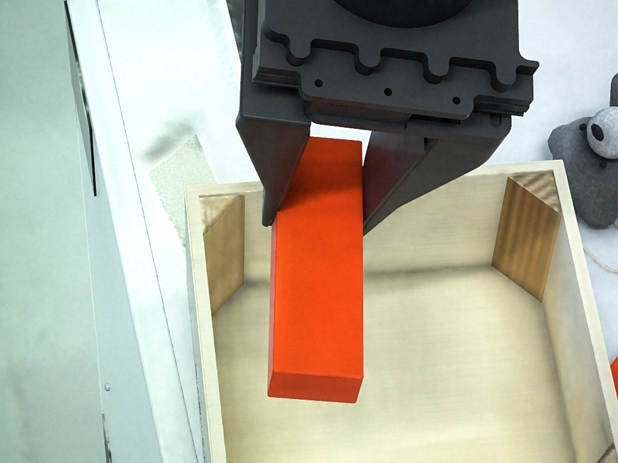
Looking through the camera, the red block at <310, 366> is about 24.1 inches away.
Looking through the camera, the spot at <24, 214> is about 69.9 inches away.
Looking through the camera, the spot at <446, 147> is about 23.5 inches away.
